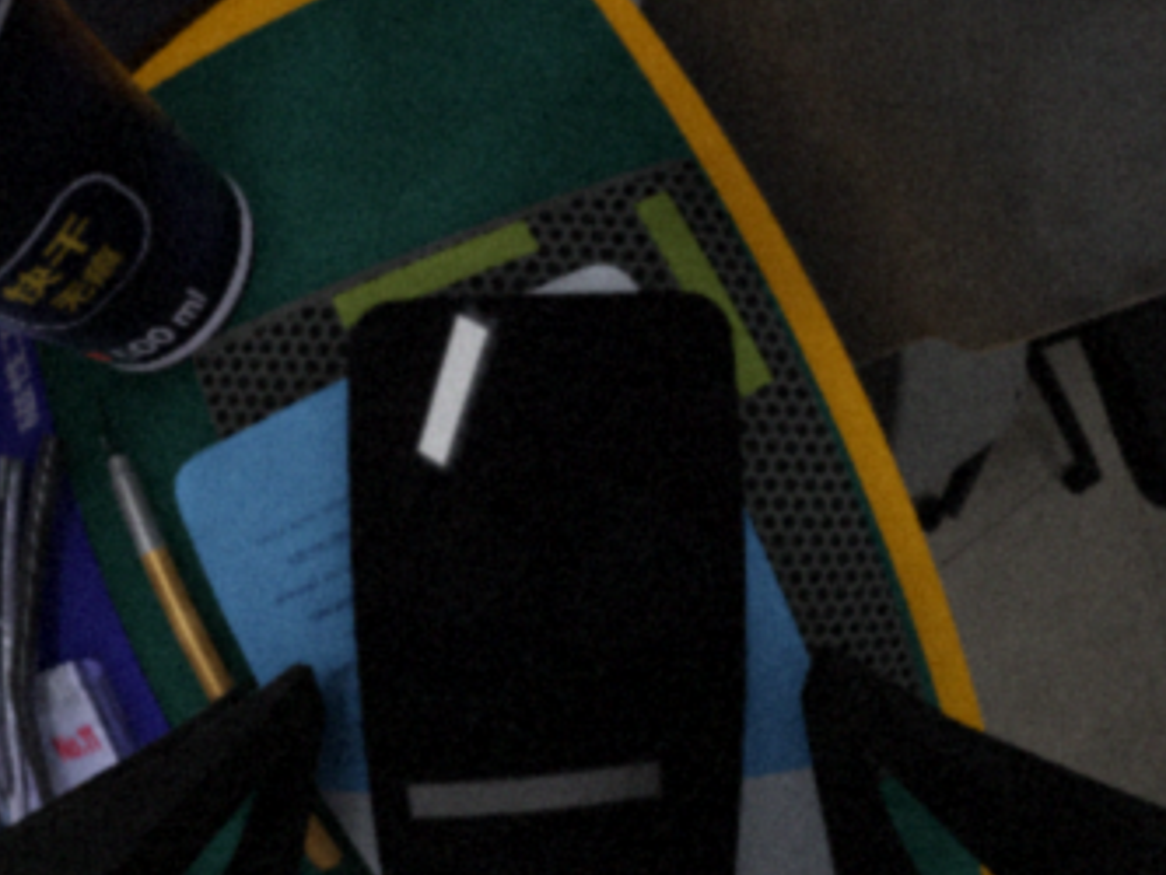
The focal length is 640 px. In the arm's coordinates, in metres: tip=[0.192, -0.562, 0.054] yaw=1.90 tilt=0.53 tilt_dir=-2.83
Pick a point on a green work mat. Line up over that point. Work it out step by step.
Green work mat: pixel (463, 36)
Where the gripper would land: (563, 676)
Error right in the picture: about -0.027 m
Error up in the picture: about 0.167 m
Picture right, in the arm's axes = (cos(yaw), sin(yaw)) = (cos(1.90), sin(1.90)) = (-0.323, 0.946)
Picture up, in the arm's axes = (-sin(yaw), cos(yaw)) = (-0.946, -0.323)
Move = error right * picture right + error up * picture up = -0.027 * (-0.323, 0.946) + 0.167 * (-0.946, -0.323) = (-0.149, -0.079) m
New position = tip + move = (0.192, -0.562) + (-0.149, -0.079) = (0.043, -0.641) m
Distance to move = sqrt((-0.149)^2 + (-0.079)^2) = 0.169 m
Already lined up (within 0.02 m)? 0.169 >= 0.02, so no
